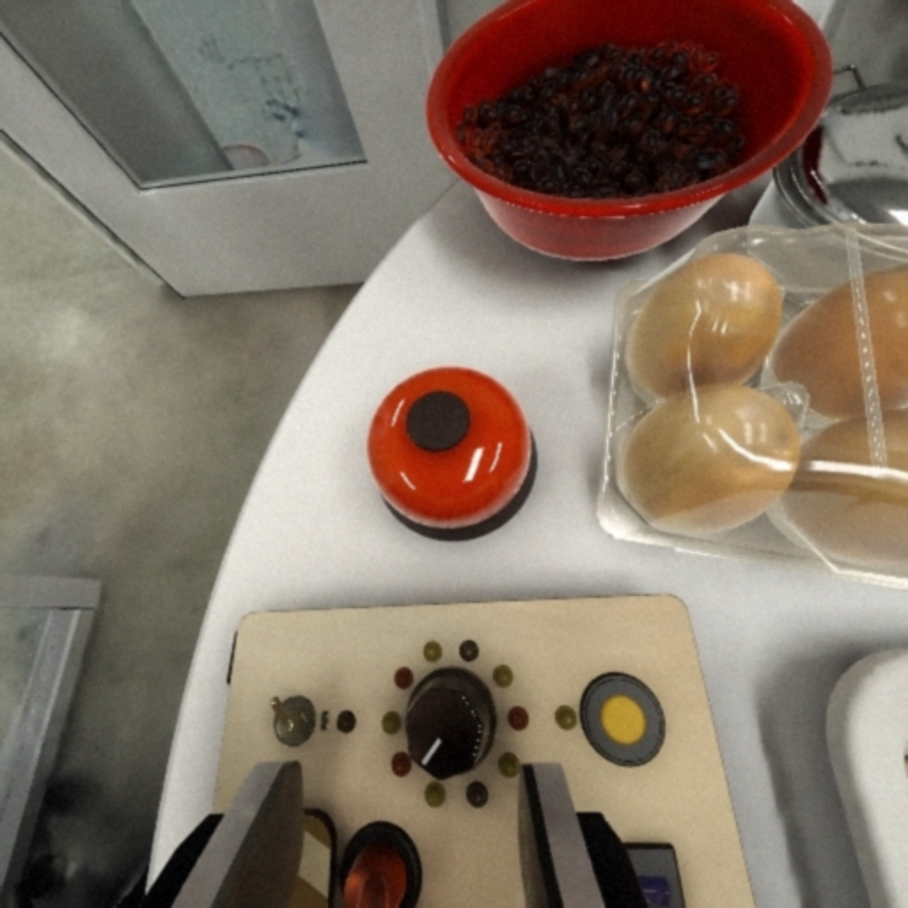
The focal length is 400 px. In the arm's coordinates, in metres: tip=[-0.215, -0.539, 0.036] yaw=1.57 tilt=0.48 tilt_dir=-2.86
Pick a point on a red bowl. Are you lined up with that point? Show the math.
Red bowl: at (784, 68)
Spot straight below the gripper: (445, 735)
Gap right in the picture ≈ 0.142 m
Gap up in the picture ≈ 0.244 m
Picture right, in the arm's axes = (cos(yaw), sin(yaw)) = (cos(1.57), sin(1.57)) = (0.001, 1.000)
Picture up, in the arm's axes = (-sin(yaw), cos(yaw)) = (-1.000, 0.001)
Move = gap right * picture right + gap up * picture up = 0.142 * (0.001, 1.000) + 0.244 * (-1.000, 0.001) = (-0.244, 0.142) m
Target = tip + move = (-0.215, -0.539) + (-0.244, 0.142) = (-0.459, -0.397) m
Distance to move = sqrt((-0.244)^2 + 0.142^2) = 0.282 m
Lined up (within 0.02 m)? 0.282 >= 0.02, so no
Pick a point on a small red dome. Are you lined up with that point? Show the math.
Small red dome: at (463, 472)
Spot straight below the gripper: (445, 735)
Gap right in the picture ≈ 0.004 m
Gap up in the picture ≈ 0.075 m
Picture right, in the arm's axes = (cos(yaw), sin(yaw)) = (cos(1.57), sin(1.57)) = (0.001, 1.000)
Picture up, in the arm's axes = (-sin(yaw), cos(yaw)) = (-1.000, 0.001)
Move = gap right * picture right + gap up * picture up = 0.004 * (0.001, 1.000) + 0.075 * (-1.000, 0.001) = (-0.075, 0.004) m
Target = tip + move = (-0.215, -0.539) + (-0.075, 0.004) = (-0.290, -0.535) m
Distance to move = sqrt((-0.075)^2 + 0.004^2) = 0.075 m
Lined up (within 0.02 m)? 0.075 >= 0.02, so no
